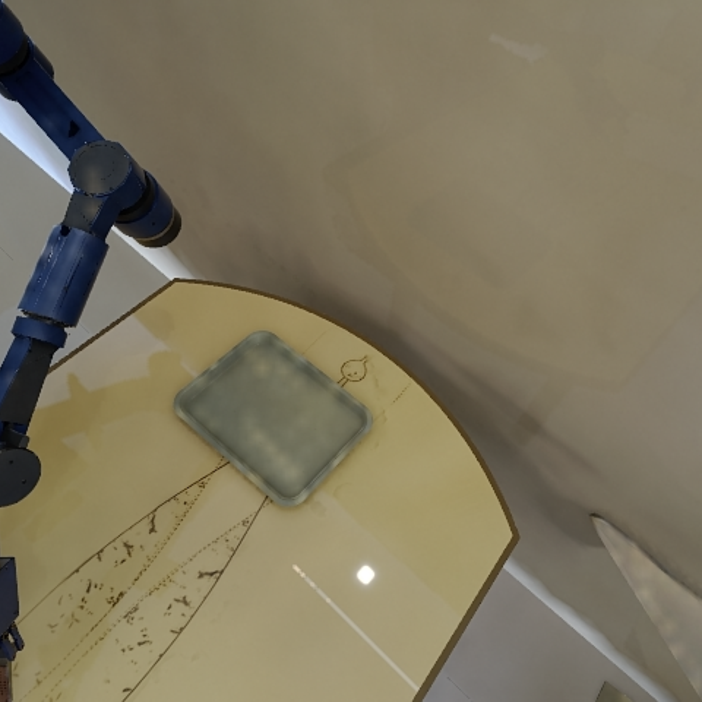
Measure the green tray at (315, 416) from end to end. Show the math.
True size: about 22.9 cm
Edges: (229, 460), (314, 365)
Size in the image = sqrt((314 - 229)^2 + (460 - 365)^2) = 127 px
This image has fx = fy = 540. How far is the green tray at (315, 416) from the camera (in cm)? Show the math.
Distance = focal length * true size / size in the image = 540 * 22.9 / 127 = 97.4 cm
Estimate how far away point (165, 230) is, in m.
0.748
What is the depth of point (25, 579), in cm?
79.4
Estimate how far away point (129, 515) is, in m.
0.859
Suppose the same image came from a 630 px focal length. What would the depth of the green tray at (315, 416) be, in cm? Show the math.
Distance = focal length * true size / size in the image = 630 * 22.9 / 127 = 113.6 cm
